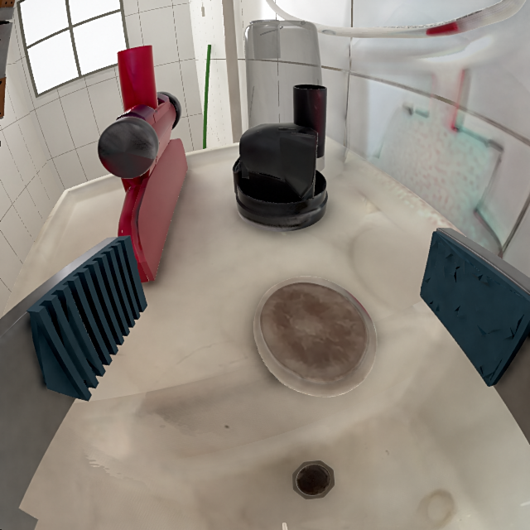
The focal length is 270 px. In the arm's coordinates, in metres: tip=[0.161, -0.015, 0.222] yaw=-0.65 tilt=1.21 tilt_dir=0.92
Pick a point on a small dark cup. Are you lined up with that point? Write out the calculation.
Small dark cup: at (320, 481)
Where the gripper would land if it went straight down: (280, 404)
Offset right in the picture ≈ 0.032 m
Offset up in the picture ≈ -0.059 m
Picture right, in the arm's axes = (cos(yaw), sin(yaw)) = (cos(-0.65), sin(-0.65)) = (0.796, -0.605)
Picture up, in the arm's axes = (-sin(yaw), cos(yaw)) = (0.605, 0.796)
Move = offset right × picture right + offset up × picture up = 0.032 × (0.796, -0.605) + (-0.059) × (0.605, 0.796) = (-0.010, -0.066) m
Goal = tip + move = (0.161, -0.015) + (-0.010, -0.066) = (0.151, -0.081) m
Length of the move = √((-0.010)² + (-0.066)²) = 0.067 m
Lined up (within 0.02 m)? 0.067 ≥ 0.02, so no
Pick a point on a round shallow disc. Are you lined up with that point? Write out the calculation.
Round shallow disc: at (306, 337)
Where the gripper would land if it went straight down: (280, 404)
Offset right in the picture ≈ 0.018 m
Offset up in the picture ≈ 0.035 m
Picture right, in the arm's axes = (cos(yaw), sin(yaw)) = (cos(-0.65), sin(-0.65)) = (0.796, -0.605)
Picture up, in the arm's axes = (-sin(yaw), cos(yaw)) = (0.605, 0.796)
Move = offset right × picture right + offset up × picture up = 0.018 × (0.796, -0.605) + 0.035 × (0.605, 0.796) = (0.036, 0.017) m
Goal = tip + move = (0.161, -0.015) + (0.036, 0.017) = (0.197, 0.002) m
Length of the move = √(0.036² + 0.017²) = 0.040 m
Lined up (within 0.02 m)? 0.040 ≥ 0.02, so no
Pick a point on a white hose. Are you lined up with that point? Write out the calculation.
White hose: at (439, 30)
Where the gripper would land if it went straight down: (280, 404)
Offset right in the picture ≈ 0.148 m
Offset up in the picture ≈ 0.189 m
Picture right, in the arm's axes = (cos(yaw), sin(yaw)) = (cos(-0.65), sin(-0.65)) = (0.796, -0.605)
Picture up, in the arm's axes = (-sin(yaw), cos(yaw)) = (0.605, 0.796)
Move = offset right × picture right + offset up × picture up = 0.148 × (0.796, -0.605) + 0.189 × (0.605, 0.796) = (0.232, 0.061) m
Goal = tip + move = (0.161, -0.015) + (0.232, 0.061) = (0.393, 0.046) m
Length of the move = √(0.232² + 0.061²) = 0.240 m
Lined up (within 0.02 m)? 0.240 ≥ 0.02, so no
